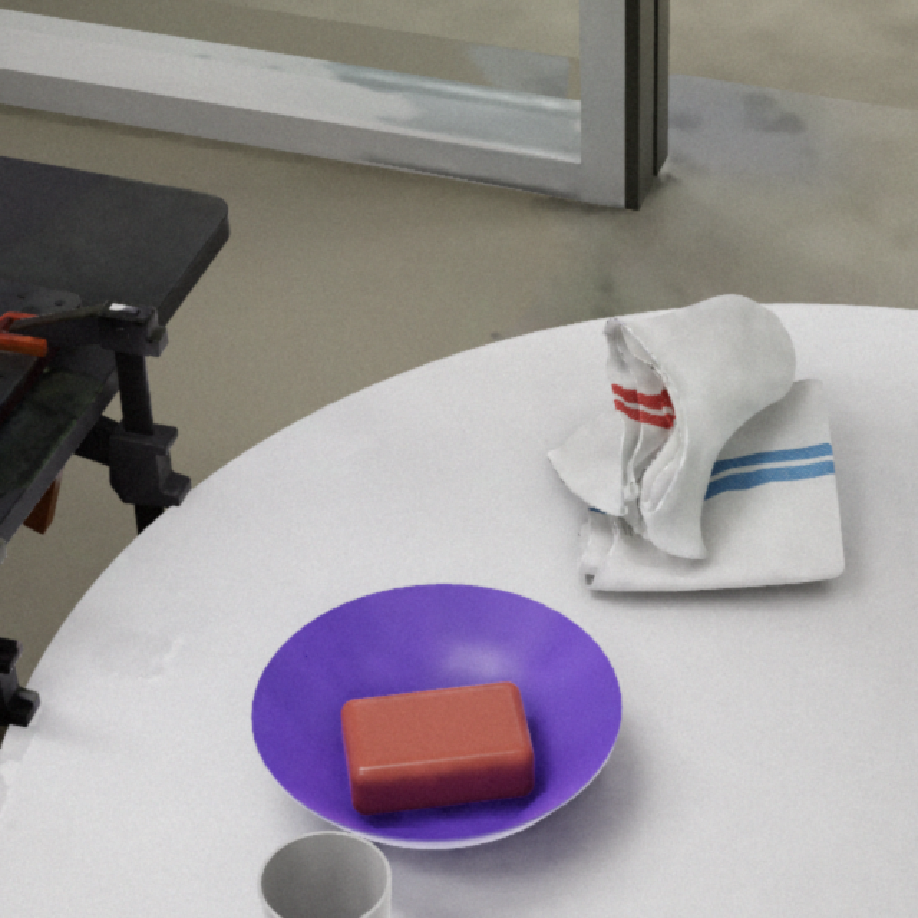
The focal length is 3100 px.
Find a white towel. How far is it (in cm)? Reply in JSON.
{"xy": [692, 400], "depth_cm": 177.9}
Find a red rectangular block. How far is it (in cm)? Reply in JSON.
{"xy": [398, 748], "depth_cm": 167.0}
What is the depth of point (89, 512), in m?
3.05
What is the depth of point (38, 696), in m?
1.76
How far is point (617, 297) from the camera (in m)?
3.30
